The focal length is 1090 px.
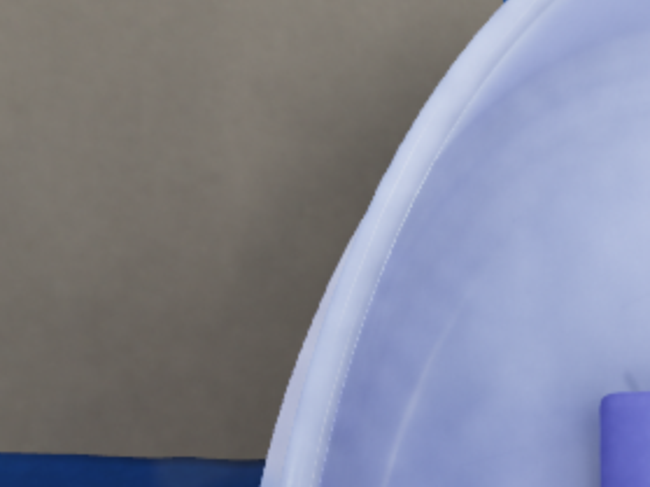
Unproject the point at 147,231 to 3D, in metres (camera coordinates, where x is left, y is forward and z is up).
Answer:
(0.027, 0.164, 0.002)

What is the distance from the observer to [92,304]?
0.156 meters

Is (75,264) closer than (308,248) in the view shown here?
Yes

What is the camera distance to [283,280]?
0.579 ft

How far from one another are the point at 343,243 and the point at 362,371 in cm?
6.2

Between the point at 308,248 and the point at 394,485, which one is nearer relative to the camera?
the point at 394,485

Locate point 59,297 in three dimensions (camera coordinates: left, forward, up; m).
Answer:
(0.038, 0.154, -0.008)

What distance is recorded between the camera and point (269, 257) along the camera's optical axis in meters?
0.176

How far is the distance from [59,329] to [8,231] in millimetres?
16

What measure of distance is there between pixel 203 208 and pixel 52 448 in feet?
0.147

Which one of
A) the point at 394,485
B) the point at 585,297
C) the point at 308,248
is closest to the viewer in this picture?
the point at 394,485

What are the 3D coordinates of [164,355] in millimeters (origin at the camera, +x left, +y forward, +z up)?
(24, 162, -17)

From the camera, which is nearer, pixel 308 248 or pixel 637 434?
pixel 637 434

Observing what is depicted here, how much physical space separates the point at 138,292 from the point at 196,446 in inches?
0.98

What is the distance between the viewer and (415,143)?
99 mm

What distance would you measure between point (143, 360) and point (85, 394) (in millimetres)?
11

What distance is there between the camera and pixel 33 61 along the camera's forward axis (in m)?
0.158

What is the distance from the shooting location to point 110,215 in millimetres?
161

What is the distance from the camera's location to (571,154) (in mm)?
152

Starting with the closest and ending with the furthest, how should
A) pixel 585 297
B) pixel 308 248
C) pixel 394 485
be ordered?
pixel 394 485 < pixel 585 297 < pixel 308 248

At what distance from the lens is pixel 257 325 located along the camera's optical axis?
0.565 ft

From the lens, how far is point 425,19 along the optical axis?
0.205 meters

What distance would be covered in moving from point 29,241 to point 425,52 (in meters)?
0.086
